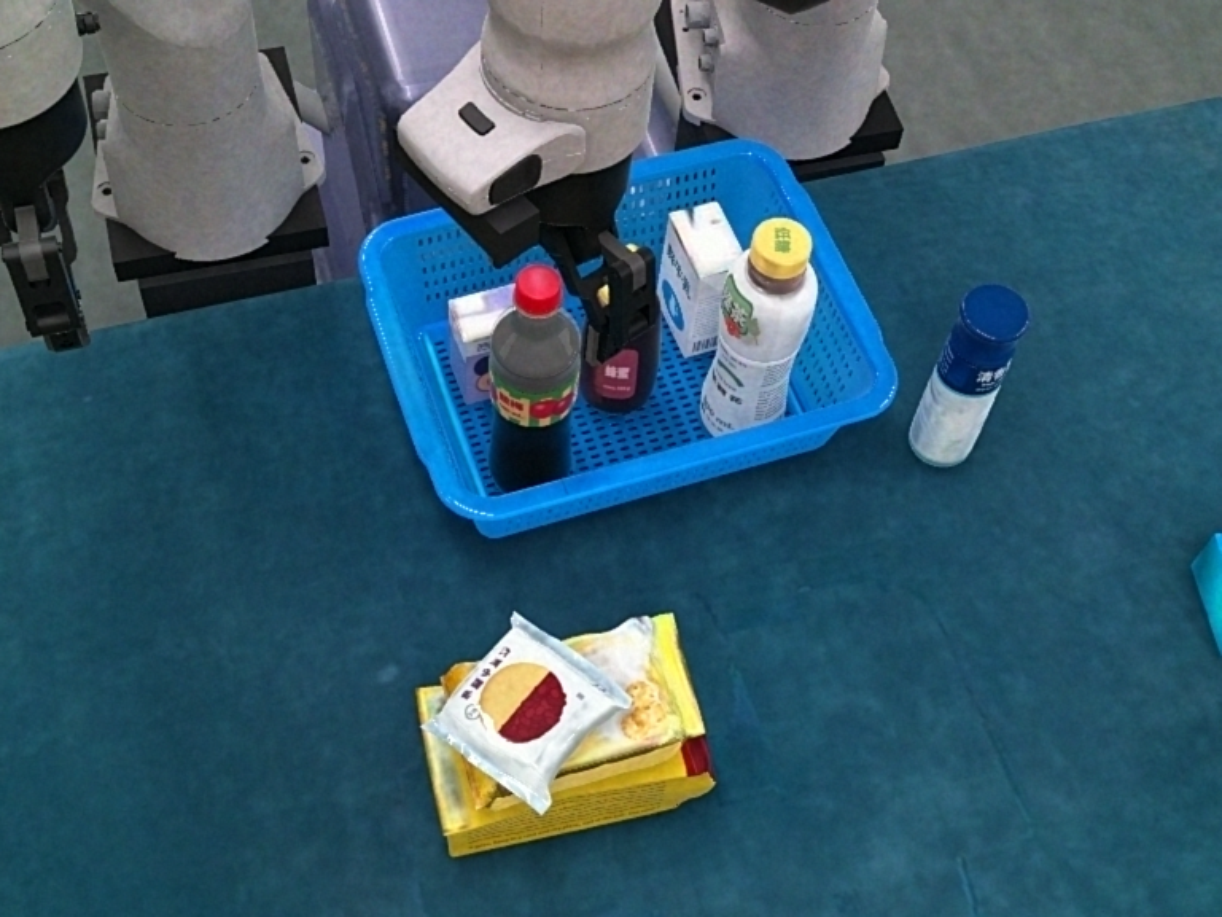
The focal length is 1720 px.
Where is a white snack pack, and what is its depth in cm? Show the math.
Position in the image: (517, 693)
Edges: (481, 770), (575, 652)
Size in the image = sqrt((575 - 481)^2 + (770 - 652)^2) = 151 px
Actual size ≈ 9.6 cm
Depth = focal length * actual size / size in the image = 1720 * 9.6 / 151 = 109.4 cm
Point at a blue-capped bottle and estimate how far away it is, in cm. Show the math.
Position in the image: (958, 395)
Edges: (924, 391), (986, 418)
Size in the image = sqrt((986 - 924)^2 + (418 - 391)^2) = 68 px
Actual size ≈ 4.9 cm
Depth = focal length * actual size / size in the image = 1720 * 4.9 / 68 = 123.9 cm
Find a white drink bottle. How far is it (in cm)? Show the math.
Position in the image: (739, 370)
Edges: (717, 340), (795, 357)
Size in the image = sqrt((795 - 717)^2 + (357 - 340)^2) = 80 px
Actual size ≈ 5.7 cm
Depth = focal length * actual size / size in the image = 1720 * 5.7 / 80 = 122.5 cm
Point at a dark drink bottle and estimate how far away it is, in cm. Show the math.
Position in the image: (538, 358)
Edges: (490, 392), (577, 392)
Size in the image = 577 - 490 = 87 px
Actual size ≈ 6.0 cm
Depth = focal length * actual size / size in the image = 1720 * 6.0 / 87 = 118.6 cm
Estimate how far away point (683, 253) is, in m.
1.29
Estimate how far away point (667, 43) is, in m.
1.52
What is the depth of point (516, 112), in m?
0.84
